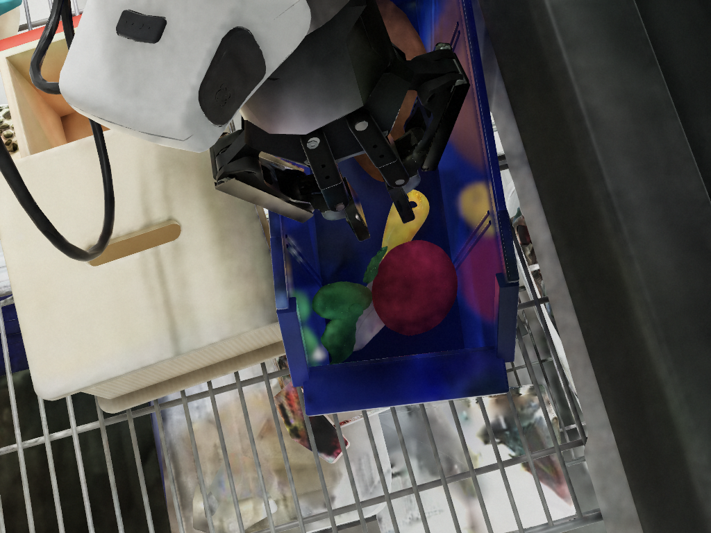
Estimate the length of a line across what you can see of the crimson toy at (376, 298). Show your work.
True span ~ 9.8 cm
Endpoints: (325, 318), (455, 270)
Span in pixels = sqrt((455 - 325)**2 + (318 - 270)**2) = 139 px
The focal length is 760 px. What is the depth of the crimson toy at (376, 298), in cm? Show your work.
Distance from the camera = focal length * true span / span in pixels = 760 * 9.8 / 139 = 53.6 cm
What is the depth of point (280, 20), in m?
0.26
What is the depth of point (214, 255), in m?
0.45
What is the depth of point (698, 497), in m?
0.23
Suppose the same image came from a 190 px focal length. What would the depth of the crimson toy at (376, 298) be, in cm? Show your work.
Distance from the camera = focal length * true span / span in pixels = 190 * 9.8 / 139 = 13.4 cm
